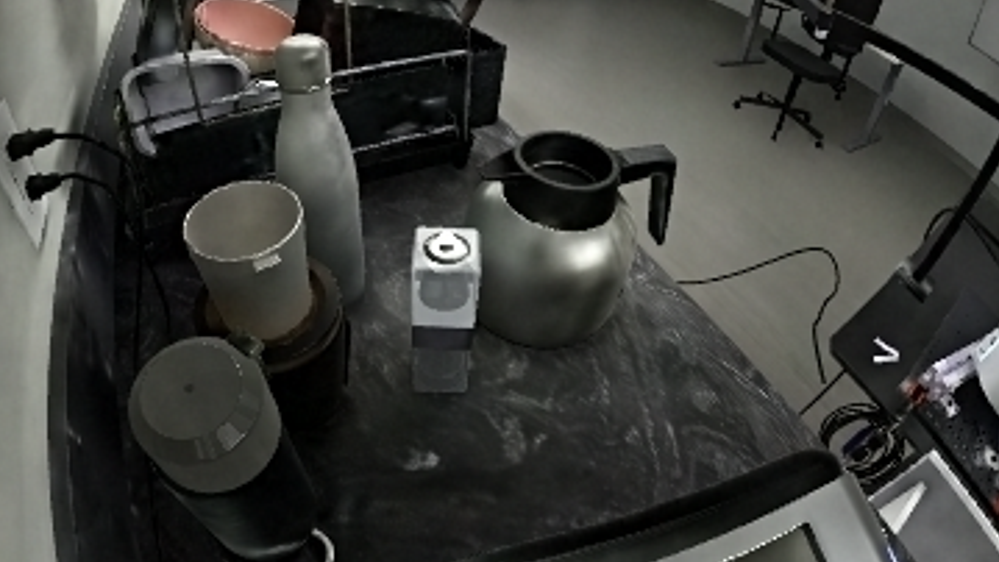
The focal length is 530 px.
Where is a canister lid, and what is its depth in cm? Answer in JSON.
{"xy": [187, 413], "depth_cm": 23.2}
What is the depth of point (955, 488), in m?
0.39
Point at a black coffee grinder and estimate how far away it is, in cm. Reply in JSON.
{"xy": [279, 527], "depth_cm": 29.8}
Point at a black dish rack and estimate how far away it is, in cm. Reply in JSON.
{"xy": [224, 143], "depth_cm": 50.0}
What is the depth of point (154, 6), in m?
0.46
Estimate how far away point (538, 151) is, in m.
0.47
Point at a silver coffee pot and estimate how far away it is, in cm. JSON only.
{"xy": [549, 235], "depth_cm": 42.1}
